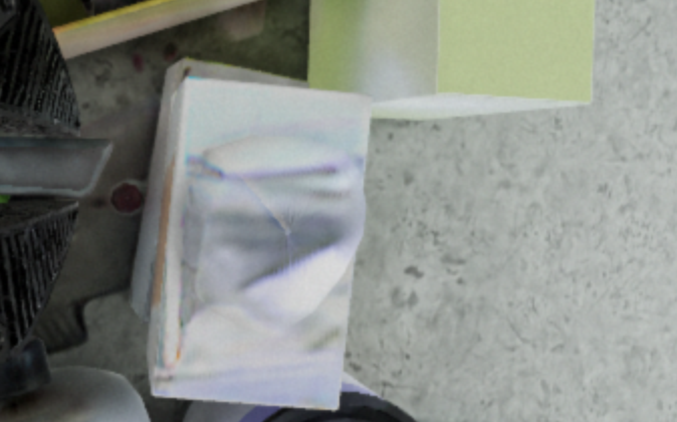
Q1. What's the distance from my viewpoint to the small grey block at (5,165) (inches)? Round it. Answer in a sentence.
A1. Seen from the camera, the small grey block at (5,165) lies at a depth of 7 in.

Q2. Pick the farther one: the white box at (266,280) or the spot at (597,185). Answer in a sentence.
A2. Of the white box at (266,280) and the spot at (597,185), the camera is farther from the spot at (597,185).

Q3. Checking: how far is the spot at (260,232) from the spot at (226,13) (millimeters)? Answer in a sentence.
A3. A string stretched from the spot at (260,232) to the spot at (226,13) would measure 145 mm.

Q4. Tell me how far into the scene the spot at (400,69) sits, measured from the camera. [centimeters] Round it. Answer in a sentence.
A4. Seen from the camera, the spot at (400,69) lies at a depth of 27 cm.

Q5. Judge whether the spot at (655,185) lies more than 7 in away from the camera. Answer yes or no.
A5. yes

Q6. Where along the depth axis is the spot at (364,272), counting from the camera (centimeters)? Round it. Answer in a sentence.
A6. From the viewpoint of this photo, the spot at (364,272) is 38 cm away.

